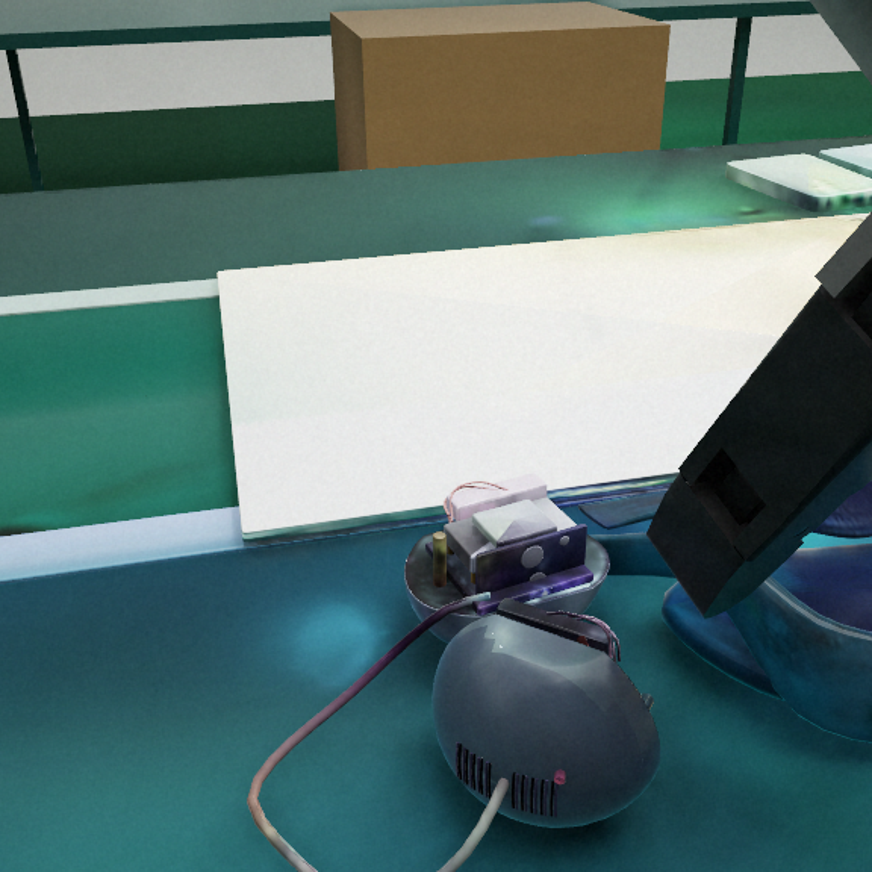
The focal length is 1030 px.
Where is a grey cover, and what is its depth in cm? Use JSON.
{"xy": [492, 719], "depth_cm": 38.6}
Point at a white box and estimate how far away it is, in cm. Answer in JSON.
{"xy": [787, 173], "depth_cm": 126.0}
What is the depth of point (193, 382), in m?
0.799
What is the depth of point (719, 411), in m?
0.712
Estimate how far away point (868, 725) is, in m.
0.438
